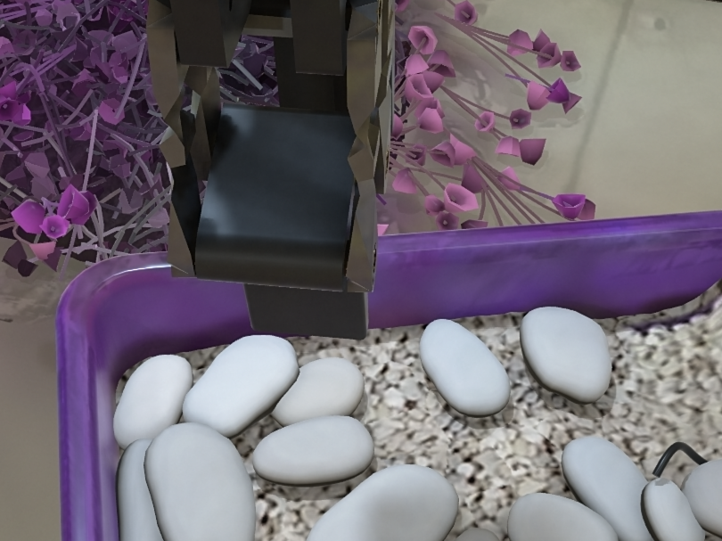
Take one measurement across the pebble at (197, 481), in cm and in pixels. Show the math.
Real span ≈ 2.8 cm
Edges: (146, 481), (251, 481)
Span in pixels = 251 − 146 = 105 px
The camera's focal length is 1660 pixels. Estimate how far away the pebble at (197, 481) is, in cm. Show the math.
Depth = focal length × real span / span in pixels = 1660 × 2.8 / 105 = 44.3 cm
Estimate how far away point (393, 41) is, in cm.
33.7
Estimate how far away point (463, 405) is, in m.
0.445
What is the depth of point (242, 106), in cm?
28.0
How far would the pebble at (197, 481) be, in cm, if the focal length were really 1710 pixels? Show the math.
Depth = focal length × real span / span in pixels = 1710 × 2.8 / 105 = 45.6 cm
